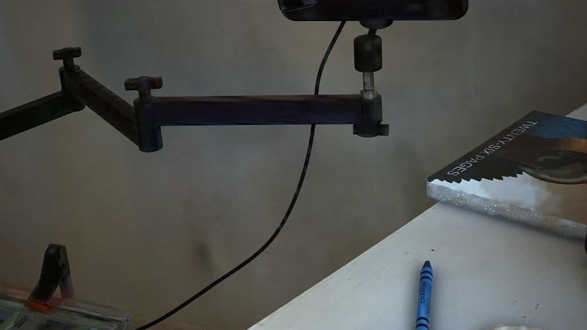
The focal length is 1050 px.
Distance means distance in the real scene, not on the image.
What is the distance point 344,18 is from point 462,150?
16.38 inches

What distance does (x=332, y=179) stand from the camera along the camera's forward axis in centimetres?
152.0

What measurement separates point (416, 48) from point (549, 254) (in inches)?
27.46

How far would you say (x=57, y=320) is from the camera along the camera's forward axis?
1.014 m

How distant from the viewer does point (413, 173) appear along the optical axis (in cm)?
141.3

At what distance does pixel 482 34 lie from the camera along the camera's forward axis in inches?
49.88

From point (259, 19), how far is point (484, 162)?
783 mm

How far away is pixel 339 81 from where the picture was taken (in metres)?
1.447

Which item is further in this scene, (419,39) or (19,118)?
(419,39)

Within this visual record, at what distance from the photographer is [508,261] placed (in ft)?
2.195

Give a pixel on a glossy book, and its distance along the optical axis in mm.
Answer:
[546,186], 736 mm

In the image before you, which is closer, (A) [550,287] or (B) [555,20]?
(A) [550,287]

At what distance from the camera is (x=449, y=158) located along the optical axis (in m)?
1.363

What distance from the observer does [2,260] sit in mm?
2272

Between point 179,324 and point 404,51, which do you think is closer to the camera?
point 179,324

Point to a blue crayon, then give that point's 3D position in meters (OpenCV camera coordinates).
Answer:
(425, 269), at (0.082, 0.065, 0.651)

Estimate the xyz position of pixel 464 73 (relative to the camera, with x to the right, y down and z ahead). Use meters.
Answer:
(0.212, -0.114, 1.303)

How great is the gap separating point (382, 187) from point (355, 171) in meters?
0.050

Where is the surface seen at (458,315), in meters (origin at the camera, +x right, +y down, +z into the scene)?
(0.097, 0.088, 0.615)
